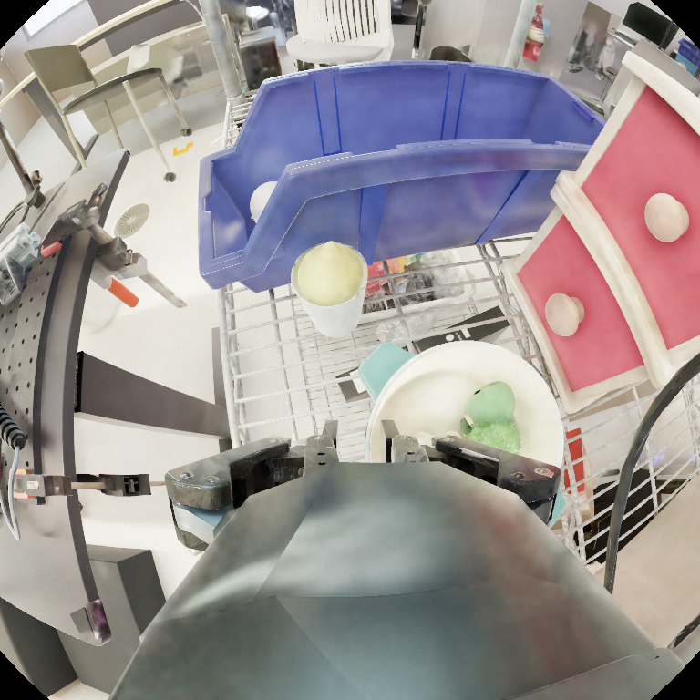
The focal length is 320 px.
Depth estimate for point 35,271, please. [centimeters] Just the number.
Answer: 24
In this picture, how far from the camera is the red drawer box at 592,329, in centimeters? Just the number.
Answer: 18
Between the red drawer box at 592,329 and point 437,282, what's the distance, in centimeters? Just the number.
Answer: 64
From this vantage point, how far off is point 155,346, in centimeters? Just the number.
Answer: 101
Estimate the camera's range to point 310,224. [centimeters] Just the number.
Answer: 19
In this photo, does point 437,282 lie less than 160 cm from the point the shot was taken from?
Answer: yes
